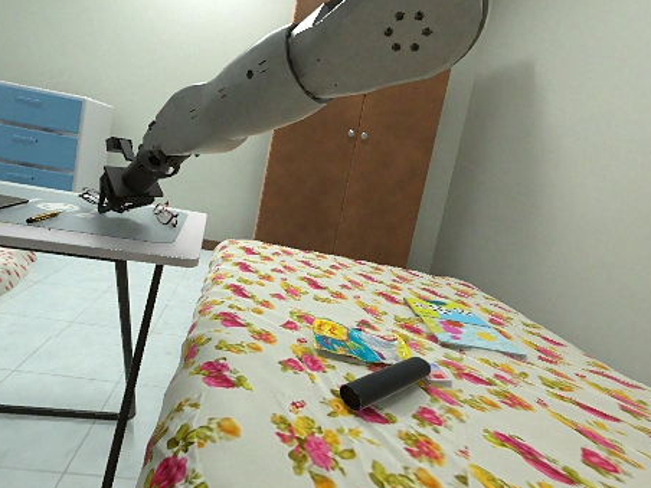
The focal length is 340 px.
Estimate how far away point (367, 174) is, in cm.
210.8
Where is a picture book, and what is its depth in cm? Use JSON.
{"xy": [487, 341], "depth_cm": 90.8}
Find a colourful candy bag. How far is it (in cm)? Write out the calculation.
Position in the image: (330, 340)
Opposite edges: (312, 332), (410, 353)
Span in pixels = sqrt((410 - 312)^2 + (353 - 332)^2) = 100 px
Physical span: about 21.3 cm
Distance = focal length * physical span / span in pixels = 340 * 21.3 / 100 = 72.4 cm
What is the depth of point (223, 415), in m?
0.457
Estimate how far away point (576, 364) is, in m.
0.896
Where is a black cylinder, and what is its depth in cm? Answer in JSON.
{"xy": [356, 393], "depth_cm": 52.1}
